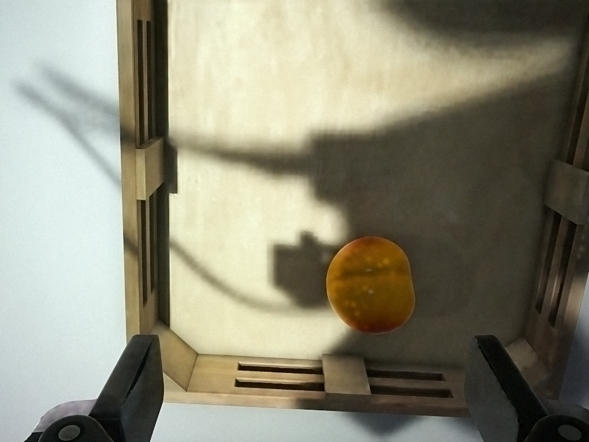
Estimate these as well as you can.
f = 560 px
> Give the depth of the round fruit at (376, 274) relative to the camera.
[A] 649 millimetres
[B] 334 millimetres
B
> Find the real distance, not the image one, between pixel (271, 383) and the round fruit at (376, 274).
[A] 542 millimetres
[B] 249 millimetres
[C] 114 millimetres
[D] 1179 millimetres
C
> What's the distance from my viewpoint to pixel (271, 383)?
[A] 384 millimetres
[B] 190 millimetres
A
